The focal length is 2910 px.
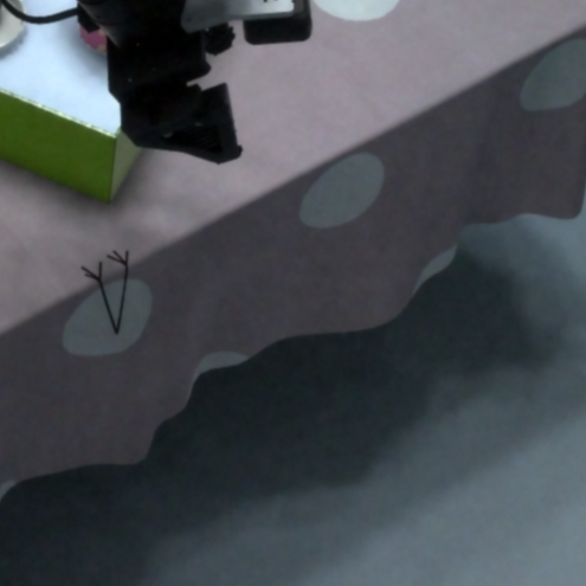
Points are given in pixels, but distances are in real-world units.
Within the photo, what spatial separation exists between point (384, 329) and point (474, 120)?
0.403 m

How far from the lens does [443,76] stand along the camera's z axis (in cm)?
212.0

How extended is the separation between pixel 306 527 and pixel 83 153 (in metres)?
0.523

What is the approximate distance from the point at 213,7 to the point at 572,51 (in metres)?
0.491

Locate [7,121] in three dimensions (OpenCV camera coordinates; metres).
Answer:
(-0.195, -0.118, 1.992)

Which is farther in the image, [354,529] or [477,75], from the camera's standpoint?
[354,529]

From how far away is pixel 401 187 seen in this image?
2.142 meters

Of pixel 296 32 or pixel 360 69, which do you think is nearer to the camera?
pixel 296 32

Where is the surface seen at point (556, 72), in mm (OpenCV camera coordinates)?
(199, -166, 2189)

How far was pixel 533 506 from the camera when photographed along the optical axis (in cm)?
243.2

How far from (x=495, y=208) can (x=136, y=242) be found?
0.388 m

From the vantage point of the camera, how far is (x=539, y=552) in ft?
7.896

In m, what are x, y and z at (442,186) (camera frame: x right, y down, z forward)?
(0.112, -0.080, 2.181)

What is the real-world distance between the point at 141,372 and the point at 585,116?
418 mm

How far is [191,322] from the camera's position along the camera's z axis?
6.848 ft

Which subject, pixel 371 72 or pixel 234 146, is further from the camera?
pixel 371 72

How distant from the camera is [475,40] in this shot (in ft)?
7.033

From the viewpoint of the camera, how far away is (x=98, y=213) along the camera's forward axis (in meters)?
2.013

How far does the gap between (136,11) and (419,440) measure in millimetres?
791

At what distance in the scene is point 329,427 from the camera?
8.045 ft

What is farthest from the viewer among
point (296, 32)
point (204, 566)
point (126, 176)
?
point (204, 566)

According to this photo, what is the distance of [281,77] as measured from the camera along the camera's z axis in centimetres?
210.2

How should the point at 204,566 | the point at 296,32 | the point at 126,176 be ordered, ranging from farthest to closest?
1. the point at 204,566
2. the point at 126,176
3. the point at 296,32
